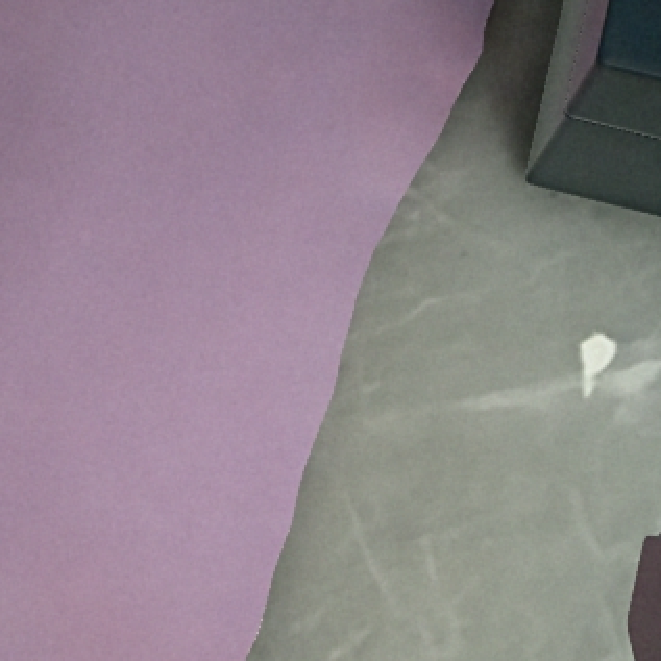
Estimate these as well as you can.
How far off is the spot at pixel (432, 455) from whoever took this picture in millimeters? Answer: 334 millimeters.
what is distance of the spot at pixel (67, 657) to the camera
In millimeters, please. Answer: 319 millimeters.
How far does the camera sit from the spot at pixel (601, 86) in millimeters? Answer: 282 millimeters.
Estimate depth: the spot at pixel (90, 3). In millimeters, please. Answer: 345 millimeters.
